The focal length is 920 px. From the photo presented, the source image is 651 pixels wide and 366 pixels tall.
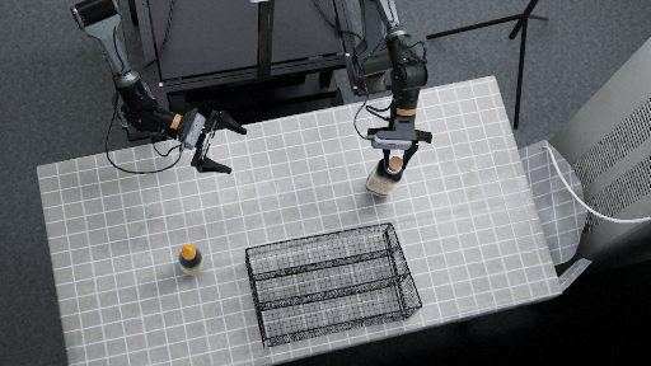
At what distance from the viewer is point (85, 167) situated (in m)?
2.290

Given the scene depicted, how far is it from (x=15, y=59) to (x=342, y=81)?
1.123 m

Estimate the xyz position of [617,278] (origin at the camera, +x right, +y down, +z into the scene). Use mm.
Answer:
(981, 323, 3077)

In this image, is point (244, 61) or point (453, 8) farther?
point (453, 8)

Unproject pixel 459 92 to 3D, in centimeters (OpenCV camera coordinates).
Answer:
(35.6, -24.1, 243.0)

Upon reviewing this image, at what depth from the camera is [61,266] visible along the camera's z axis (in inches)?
87.17

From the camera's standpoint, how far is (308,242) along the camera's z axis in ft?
7.240

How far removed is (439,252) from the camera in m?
2.301

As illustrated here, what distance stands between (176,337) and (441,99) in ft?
3.013

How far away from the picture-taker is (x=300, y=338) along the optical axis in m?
2.129

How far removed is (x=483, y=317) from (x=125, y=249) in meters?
1.296

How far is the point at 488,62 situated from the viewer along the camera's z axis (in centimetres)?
326.8

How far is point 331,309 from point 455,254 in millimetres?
354

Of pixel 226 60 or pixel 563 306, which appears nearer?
pixel 226 60

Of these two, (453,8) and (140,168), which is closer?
(140,168)

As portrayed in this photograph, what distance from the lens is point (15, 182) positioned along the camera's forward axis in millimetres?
3005

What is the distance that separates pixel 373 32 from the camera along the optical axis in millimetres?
2190
